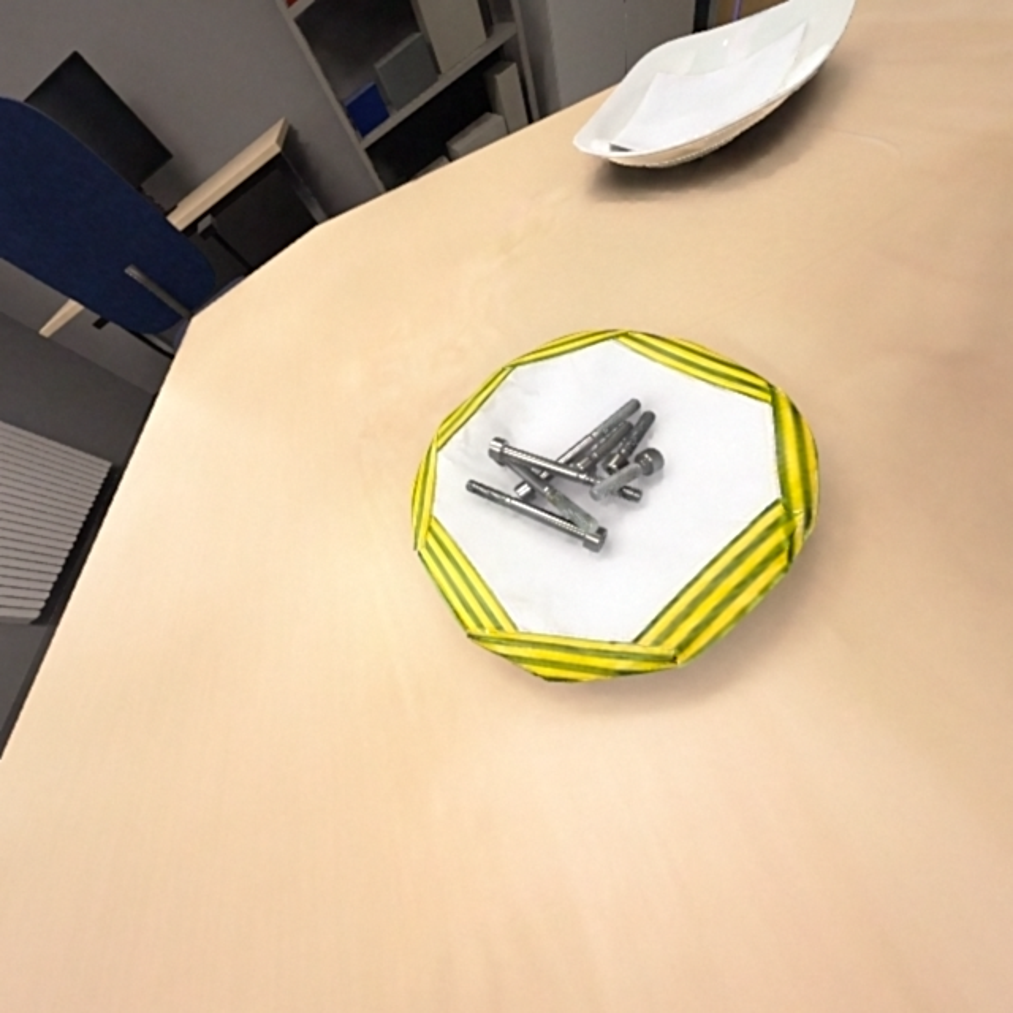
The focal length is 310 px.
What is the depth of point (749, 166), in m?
0.20
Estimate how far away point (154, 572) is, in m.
0.25
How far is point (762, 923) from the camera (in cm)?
7.7
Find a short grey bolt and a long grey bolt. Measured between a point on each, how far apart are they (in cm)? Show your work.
Short grey bolt: pixel (605, 488), depth ≈ 11.4 cm
Long grey bolt: pixel (504, 451), depth ≈ 13.6 cm
Gap in the image plane ≈ 4.1 cm
Depth gap = 13.6 − 11.4 = 2.2 cm
Distance = √(gap in the image plane² + depth gap²) = √(4.1² + 2.2²) = 4.7 cm
